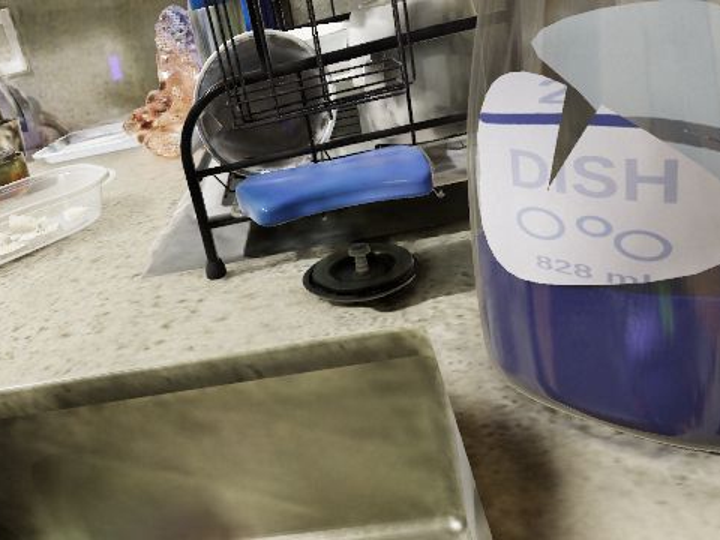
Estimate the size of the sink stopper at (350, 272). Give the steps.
Actual size ≈ 7.9 cm
Endpoints: (306, 272), (417, 272)
Size in pixels = 417 − 306 = 111 px
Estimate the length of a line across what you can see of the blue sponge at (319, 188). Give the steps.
Actual size ≈ 11.5 cm
Endpoints: (238, 205), (430, 166)
Size in pixels = √((430 − 238)² + (205 − 166)²) = 196 px
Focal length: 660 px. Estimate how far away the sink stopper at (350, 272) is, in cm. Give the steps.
Distance = focal length × actual size / size in pixels = 660 × 7.9 / 111 = 47.0 cm
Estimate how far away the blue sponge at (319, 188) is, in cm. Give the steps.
Distance = focal length × actual size / size in pixels = 660 × 11.5 / 196 = 38.7 cm
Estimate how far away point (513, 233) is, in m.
0.27
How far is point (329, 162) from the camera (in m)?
0.43
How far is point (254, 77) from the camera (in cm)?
44.9
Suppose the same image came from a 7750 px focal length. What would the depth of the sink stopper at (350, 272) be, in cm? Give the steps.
Distance = focal length × actual size / size in pixels = 7750 × 7.9 / 111 = 551.6 cm
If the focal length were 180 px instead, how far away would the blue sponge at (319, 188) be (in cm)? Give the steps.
Distance = focal length × actual size / size in pixels = 180 × 11.5 / 196 = 10.6 cm
